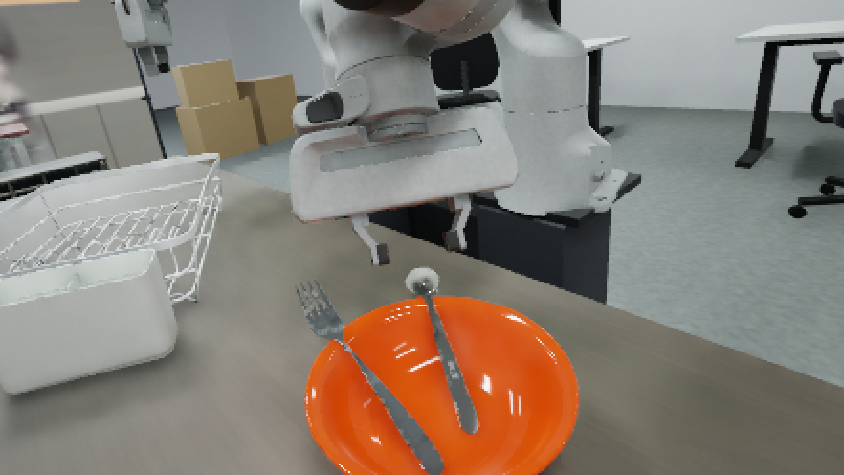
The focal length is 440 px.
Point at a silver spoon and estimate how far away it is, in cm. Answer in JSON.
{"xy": [429, 278], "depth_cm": 39.5}
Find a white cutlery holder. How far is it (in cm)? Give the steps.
Pixel: (90, 330)
Endpoints: (55, 268), (82, 377)
Span in the image = √((82 - 55)² + (377 - 268)²) = 112 px
Real span ≈ 10.5 cm
Depth = focal length × real span / span in the image = 440 × 10.5 / 112 = 41.2 cm
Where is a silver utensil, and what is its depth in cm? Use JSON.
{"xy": [425, 451], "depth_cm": 27.6}
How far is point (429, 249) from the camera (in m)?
0.572
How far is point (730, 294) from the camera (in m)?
1.544
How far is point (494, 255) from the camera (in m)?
0.691
